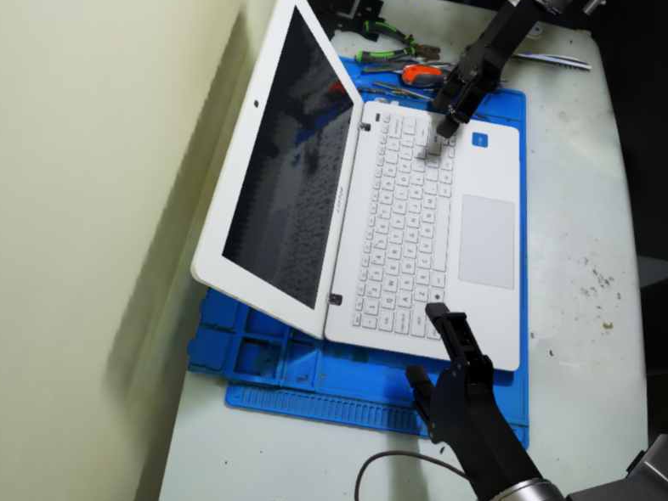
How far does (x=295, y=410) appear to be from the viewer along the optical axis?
0.44m

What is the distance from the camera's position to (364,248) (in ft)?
1.58

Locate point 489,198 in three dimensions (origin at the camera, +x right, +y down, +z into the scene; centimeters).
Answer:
(18.2, -6.1, 51.1)

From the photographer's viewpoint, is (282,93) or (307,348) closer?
(282,93)

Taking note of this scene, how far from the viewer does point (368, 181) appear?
51.0 centimetres

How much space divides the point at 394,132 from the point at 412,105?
0.07m

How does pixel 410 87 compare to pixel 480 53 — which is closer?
pixel 480 53

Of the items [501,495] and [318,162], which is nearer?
[501,495]

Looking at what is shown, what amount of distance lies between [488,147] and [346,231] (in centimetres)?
21.2

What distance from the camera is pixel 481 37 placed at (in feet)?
1.49

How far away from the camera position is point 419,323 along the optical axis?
1.496 feet

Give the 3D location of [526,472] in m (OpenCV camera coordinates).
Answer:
(0.124, 0.142, 0.289)

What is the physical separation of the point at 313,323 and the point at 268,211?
4.99 inches

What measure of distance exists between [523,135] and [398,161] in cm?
18.6

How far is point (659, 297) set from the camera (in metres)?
0.60

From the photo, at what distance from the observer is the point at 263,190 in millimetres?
365

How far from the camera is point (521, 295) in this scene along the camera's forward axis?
0.50 metres
